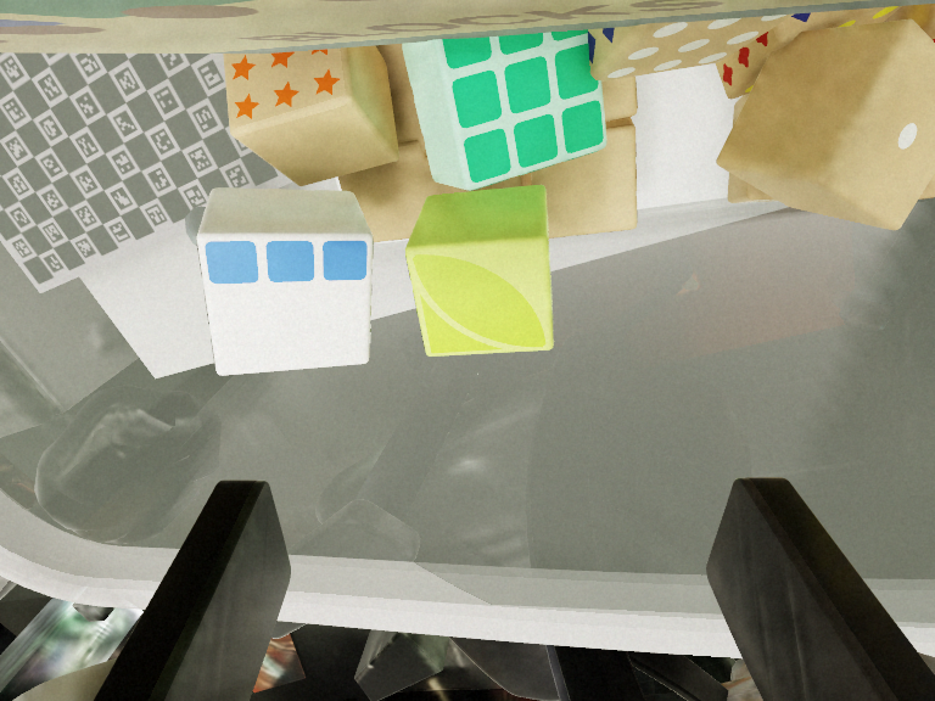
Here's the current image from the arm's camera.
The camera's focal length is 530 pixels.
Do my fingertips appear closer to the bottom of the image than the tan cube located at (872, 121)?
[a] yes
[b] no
[a]
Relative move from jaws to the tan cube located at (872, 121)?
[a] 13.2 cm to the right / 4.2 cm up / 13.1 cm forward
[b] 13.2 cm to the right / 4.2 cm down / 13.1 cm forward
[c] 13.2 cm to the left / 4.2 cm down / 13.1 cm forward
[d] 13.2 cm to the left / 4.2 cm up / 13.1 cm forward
[a]
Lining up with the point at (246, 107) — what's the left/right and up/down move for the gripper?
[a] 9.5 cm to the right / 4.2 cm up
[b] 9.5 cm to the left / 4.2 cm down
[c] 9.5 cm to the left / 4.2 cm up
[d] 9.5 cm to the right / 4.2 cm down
[c]
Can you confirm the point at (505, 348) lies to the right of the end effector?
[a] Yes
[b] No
[a]
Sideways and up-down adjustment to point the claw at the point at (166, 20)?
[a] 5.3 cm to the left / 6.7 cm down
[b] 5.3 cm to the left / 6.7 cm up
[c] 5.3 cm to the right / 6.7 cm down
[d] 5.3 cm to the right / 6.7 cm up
[b]
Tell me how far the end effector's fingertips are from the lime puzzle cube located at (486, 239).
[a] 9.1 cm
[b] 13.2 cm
[b]
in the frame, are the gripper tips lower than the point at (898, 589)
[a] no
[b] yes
[a]
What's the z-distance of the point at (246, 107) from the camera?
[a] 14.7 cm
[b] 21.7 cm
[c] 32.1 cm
[b]
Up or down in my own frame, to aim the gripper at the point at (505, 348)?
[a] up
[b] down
[b]
